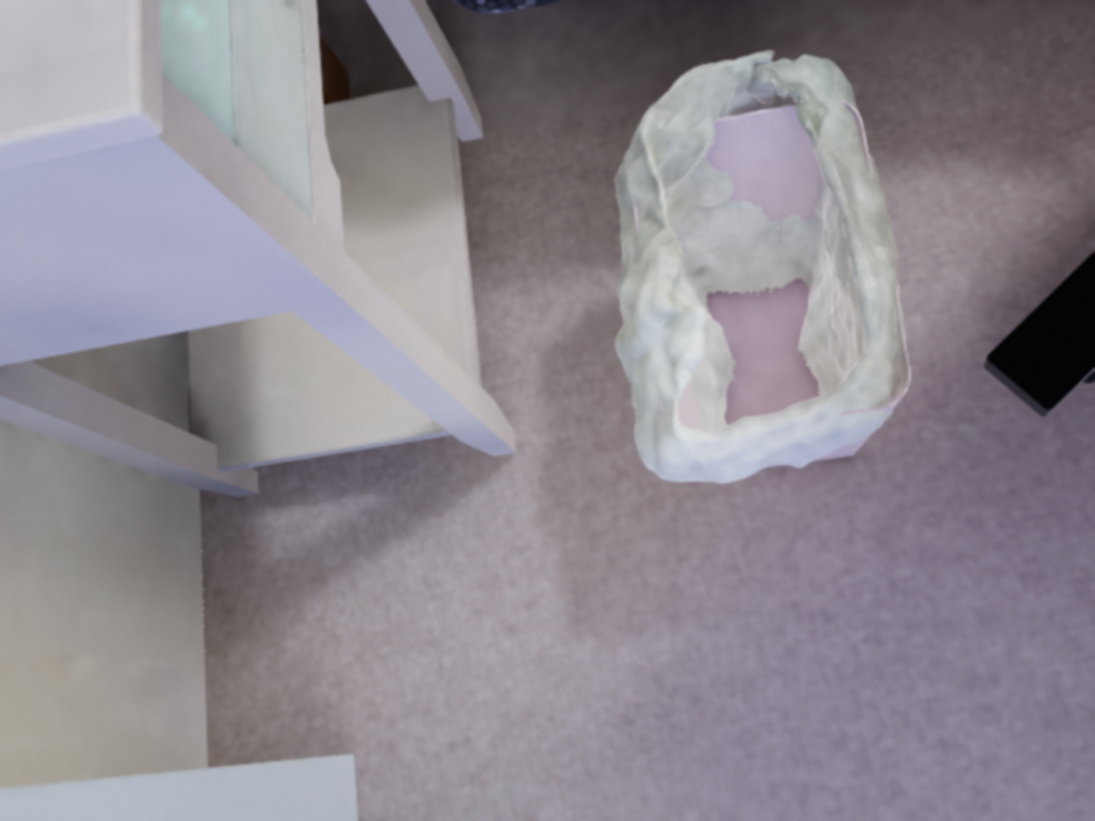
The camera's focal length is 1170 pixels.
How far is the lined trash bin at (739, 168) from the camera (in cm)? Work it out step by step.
Physical size ≈ 29.0 cm
Opposite edges: (707, 64), (790, 466)
Apparent size = √((790 − 707)² + (466 − 64)²) = 410 px
Distance = focal length × physical size / apparent size = 1170 × 29.0 / 410 = 82.8 cm
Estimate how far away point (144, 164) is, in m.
0.504
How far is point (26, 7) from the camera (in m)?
0.461
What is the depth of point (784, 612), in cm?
101.4
